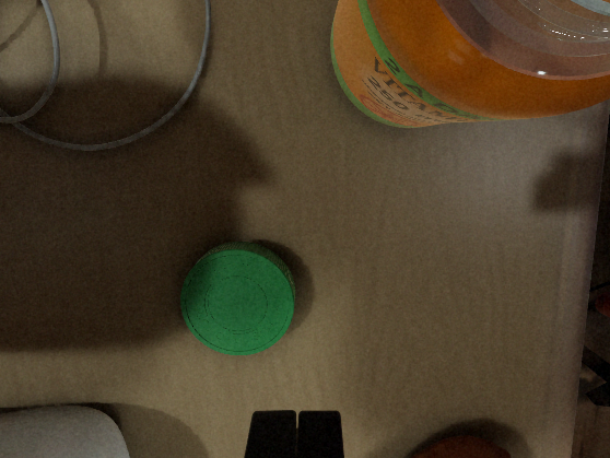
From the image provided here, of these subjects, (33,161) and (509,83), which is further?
(33,161)

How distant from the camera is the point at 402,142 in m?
0.25

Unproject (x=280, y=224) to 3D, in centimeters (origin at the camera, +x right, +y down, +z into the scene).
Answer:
(-1.5, -0.3, 26.4)

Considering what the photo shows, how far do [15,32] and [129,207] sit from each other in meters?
0.12

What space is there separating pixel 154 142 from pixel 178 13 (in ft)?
0.24

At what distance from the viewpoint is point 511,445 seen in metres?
0.30

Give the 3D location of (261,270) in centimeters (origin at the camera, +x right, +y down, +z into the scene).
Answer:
(-2.6, 2.5, 25.2)

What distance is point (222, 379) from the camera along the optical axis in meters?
0.29

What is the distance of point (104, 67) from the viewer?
0.799ft

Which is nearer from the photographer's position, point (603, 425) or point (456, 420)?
point (456, 420)

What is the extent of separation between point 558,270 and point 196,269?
22.9cm

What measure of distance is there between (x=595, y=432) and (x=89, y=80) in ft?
4.85

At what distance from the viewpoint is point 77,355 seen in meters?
0.29

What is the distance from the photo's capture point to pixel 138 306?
277mm

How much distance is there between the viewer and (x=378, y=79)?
14.9cm

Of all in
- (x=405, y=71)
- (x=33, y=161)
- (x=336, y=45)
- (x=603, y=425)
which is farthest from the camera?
(x=603, y=425)

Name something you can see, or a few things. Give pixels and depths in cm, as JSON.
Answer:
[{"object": "green round lid", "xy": [220, 301], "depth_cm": 25.6}]

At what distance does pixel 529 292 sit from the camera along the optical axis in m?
0.27
